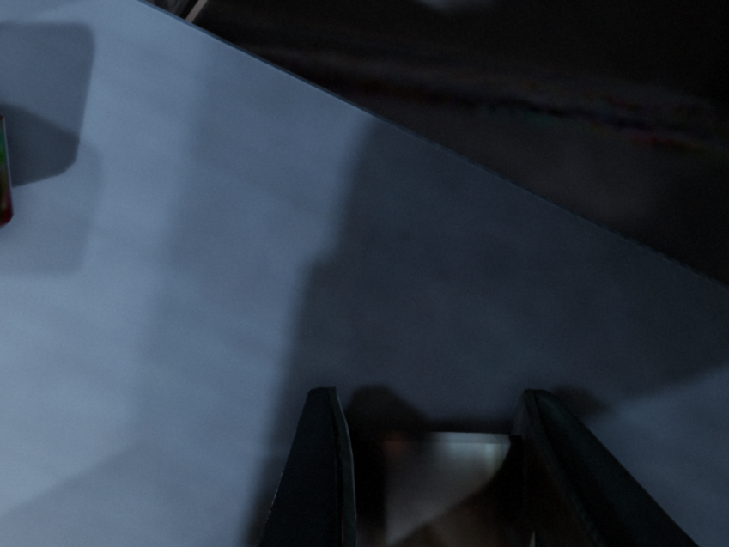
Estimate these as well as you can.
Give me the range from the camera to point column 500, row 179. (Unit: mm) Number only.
129
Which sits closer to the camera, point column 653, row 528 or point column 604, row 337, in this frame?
point column 653, row 528
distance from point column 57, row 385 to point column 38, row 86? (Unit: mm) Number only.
40
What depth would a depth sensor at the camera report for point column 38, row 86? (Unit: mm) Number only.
120
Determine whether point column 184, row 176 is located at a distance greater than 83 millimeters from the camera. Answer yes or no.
yes
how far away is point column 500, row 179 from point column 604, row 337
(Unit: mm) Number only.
26
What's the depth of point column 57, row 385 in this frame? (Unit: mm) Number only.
121
